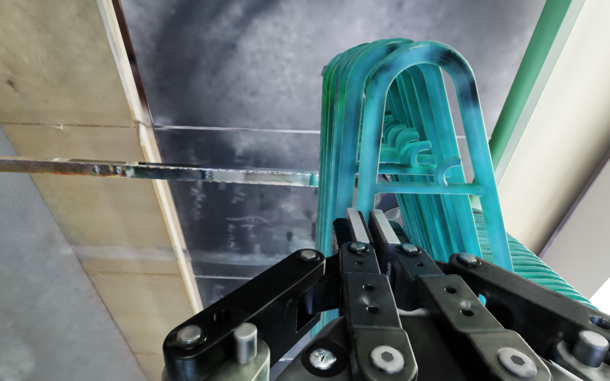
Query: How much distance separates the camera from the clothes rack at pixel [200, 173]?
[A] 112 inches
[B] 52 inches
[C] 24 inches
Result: [C]
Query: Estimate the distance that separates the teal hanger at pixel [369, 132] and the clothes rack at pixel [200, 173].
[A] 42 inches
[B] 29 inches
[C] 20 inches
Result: [C]
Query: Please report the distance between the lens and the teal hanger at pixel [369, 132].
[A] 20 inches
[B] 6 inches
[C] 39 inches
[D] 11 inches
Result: [B]
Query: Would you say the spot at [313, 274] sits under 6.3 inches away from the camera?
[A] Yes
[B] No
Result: [A]
